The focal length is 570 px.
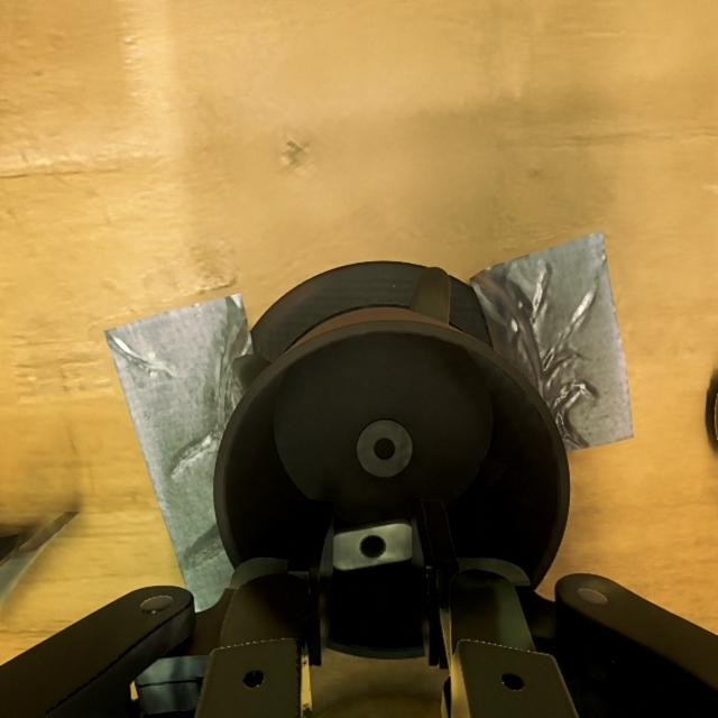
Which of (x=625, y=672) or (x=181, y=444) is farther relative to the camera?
(x=181, y=444)

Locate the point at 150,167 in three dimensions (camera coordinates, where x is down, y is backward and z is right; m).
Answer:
(-0.060, -0.179, -0.066)

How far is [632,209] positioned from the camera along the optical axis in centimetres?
18.1

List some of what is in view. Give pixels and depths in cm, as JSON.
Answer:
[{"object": "washer", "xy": [367, 443], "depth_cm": 18.7}]

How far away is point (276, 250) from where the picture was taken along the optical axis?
18.3cm

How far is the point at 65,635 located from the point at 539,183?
0.555ft

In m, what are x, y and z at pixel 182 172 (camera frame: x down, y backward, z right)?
(-0.059, -0.179, -0.056)

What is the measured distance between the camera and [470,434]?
19.0cm

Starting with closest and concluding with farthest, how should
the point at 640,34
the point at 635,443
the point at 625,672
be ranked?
the point at 625,672
the point at 640,34
the point at 635,443

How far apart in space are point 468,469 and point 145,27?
0.566 feet

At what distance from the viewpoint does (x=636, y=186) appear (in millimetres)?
180

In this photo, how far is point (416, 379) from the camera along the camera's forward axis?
0.187m

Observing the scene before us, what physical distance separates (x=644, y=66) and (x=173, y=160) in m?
0.149

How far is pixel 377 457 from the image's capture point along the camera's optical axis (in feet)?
0.617

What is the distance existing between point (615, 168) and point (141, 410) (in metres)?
0.173

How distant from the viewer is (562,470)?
124 millimetres

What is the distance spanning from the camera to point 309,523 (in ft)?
0.410

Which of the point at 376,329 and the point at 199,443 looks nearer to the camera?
the point at 376,329
